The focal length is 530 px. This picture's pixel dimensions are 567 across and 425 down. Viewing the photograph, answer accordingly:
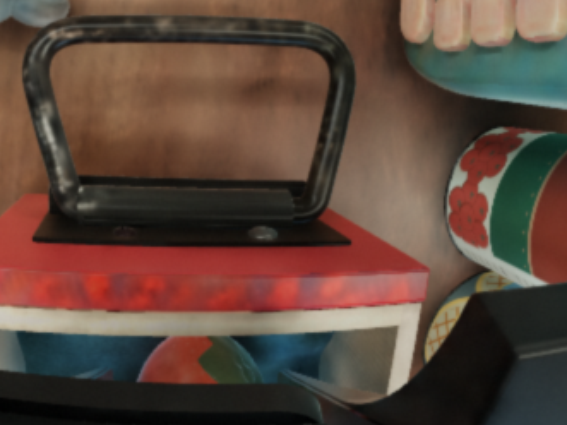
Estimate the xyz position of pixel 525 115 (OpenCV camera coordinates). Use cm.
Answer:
(11.5, -4.1, 23.2)

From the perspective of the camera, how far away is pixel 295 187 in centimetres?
16.9

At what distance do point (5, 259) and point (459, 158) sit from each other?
184mm

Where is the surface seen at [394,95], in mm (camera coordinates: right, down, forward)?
(46, -46, 211)

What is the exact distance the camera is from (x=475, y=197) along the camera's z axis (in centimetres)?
20.6

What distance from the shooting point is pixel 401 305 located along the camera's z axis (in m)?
0.13

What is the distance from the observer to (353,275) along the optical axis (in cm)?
12.5

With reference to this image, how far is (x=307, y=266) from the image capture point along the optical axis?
4.99 inches

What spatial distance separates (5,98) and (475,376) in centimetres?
17.8

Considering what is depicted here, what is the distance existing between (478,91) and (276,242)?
3.17 inches

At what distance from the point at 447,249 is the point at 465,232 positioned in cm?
1.9

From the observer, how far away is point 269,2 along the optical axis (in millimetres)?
190

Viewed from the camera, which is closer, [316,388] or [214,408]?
[214,408]

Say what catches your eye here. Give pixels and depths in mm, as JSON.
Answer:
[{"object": "wooden drawer", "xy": [276, 283], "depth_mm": 120}]

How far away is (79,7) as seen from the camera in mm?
171

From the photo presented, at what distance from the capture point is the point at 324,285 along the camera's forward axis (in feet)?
0.41
